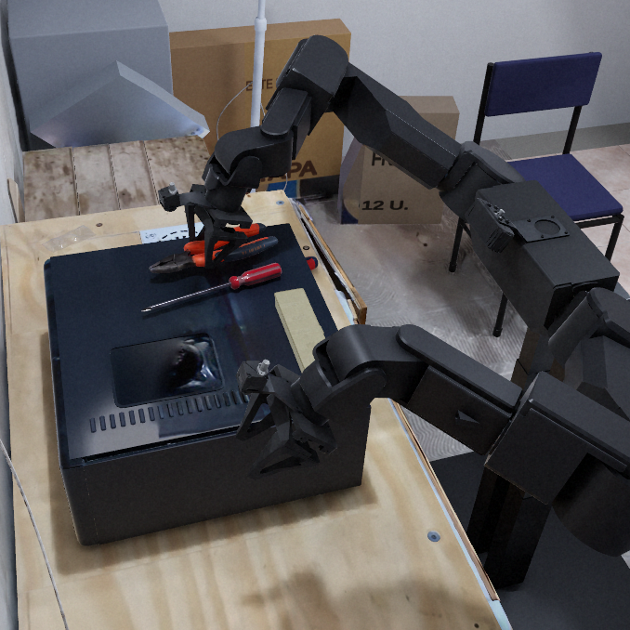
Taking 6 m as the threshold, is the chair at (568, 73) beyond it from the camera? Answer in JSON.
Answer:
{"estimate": false}
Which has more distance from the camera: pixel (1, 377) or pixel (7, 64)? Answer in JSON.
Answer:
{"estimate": "pixel (7, 64)"}
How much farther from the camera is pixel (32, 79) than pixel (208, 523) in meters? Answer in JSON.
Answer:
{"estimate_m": 1.42}
